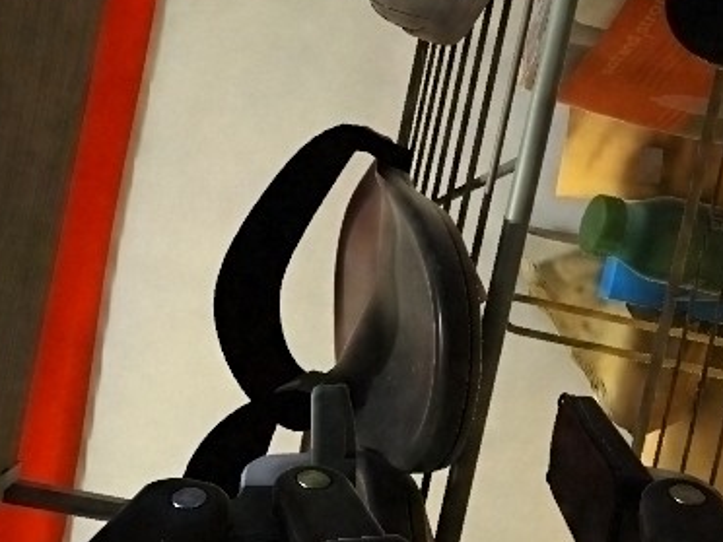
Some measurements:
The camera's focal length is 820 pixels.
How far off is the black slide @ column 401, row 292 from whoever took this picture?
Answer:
275 mm
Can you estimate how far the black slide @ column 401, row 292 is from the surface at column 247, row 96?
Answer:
703 mm
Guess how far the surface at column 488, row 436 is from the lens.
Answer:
974 mm
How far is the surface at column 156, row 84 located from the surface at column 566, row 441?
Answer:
841 mm
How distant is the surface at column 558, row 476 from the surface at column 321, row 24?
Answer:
843 mm
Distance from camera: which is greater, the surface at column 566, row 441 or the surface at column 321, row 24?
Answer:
the surface at column 321, row 24
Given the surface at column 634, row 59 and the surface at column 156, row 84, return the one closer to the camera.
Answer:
the surface at column 634, row 59
